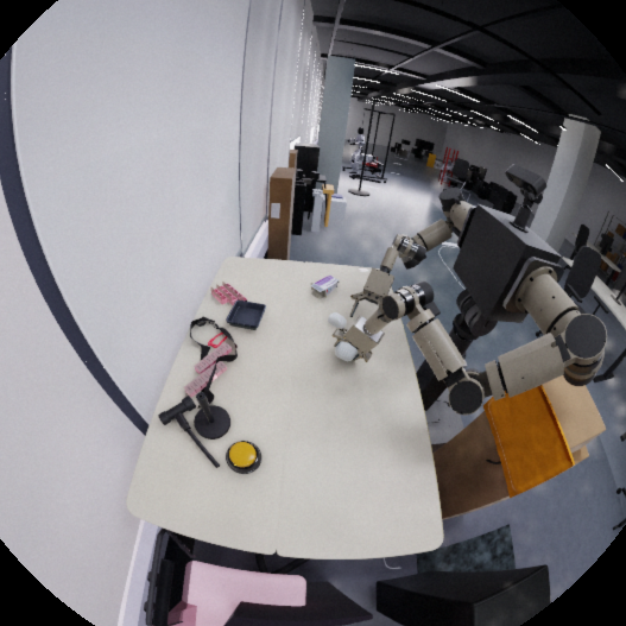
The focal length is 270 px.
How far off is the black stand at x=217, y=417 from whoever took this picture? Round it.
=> Approx. 62 centimetres.
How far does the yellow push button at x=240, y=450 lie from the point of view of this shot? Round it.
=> Approx. 55 centimetres.
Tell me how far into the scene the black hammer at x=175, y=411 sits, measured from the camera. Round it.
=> Approx. 59 centimetres.
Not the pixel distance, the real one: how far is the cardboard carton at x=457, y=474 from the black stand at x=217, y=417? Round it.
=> Approx. 85 centimetres.
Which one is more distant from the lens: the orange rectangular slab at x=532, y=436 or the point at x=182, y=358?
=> The point at x=182, y=358.
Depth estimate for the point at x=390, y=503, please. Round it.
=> Approx. 51 centimetres.
